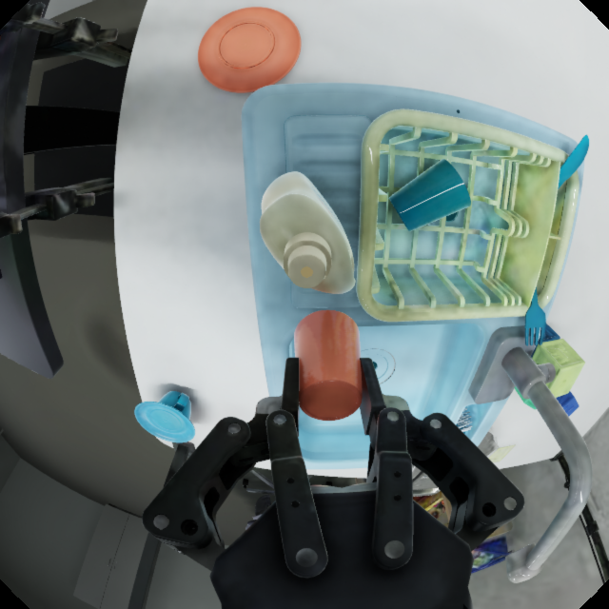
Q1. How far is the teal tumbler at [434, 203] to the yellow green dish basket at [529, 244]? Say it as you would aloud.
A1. ninety-seven millimetres

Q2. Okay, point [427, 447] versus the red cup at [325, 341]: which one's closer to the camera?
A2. point [427, 447]

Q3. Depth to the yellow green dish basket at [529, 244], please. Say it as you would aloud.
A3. one hundred seventy-seven millimetres

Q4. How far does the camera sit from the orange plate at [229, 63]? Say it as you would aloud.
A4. one hundred eighty-one millimetres

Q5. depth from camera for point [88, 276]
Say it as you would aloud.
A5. one thousand twenty-two millimetres

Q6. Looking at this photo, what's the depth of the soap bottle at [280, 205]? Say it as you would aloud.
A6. ninety-six millimetres

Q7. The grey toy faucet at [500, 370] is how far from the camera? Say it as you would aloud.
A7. two hundred ten millimetres

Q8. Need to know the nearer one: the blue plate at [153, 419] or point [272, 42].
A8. point [272, 42]

